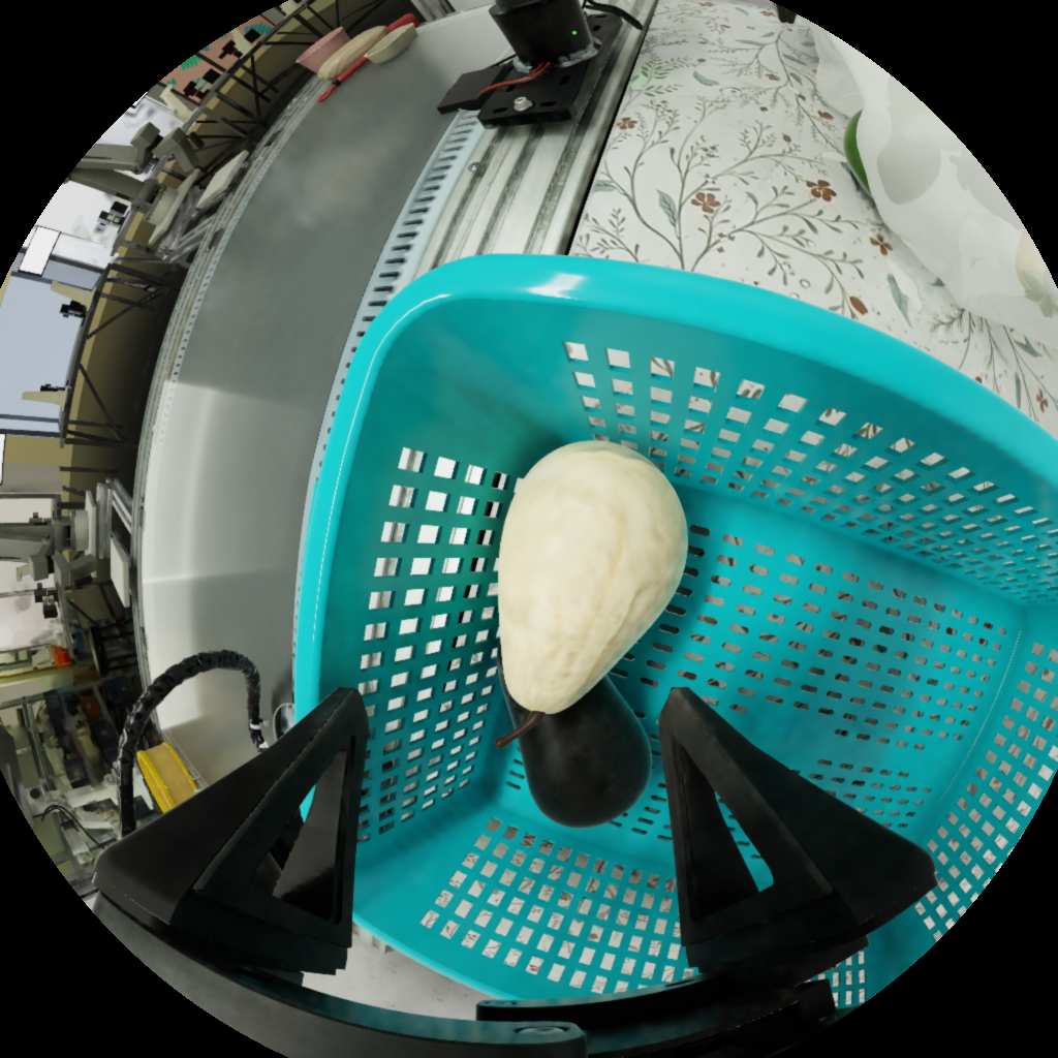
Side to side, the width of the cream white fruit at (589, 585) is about 5.5 cm.
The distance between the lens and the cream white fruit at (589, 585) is 10.6 cm.
